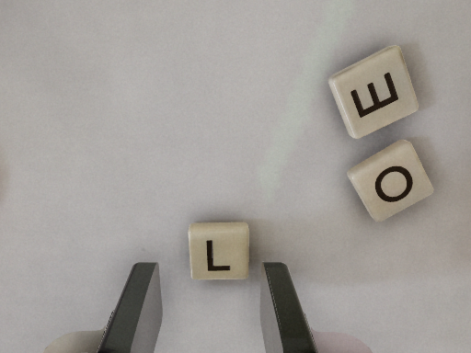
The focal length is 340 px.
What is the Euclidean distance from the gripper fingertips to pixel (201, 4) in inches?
3.2

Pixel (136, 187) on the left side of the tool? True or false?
True

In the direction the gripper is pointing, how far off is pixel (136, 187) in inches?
0.4

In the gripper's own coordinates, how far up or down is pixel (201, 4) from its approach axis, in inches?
up by 3.2

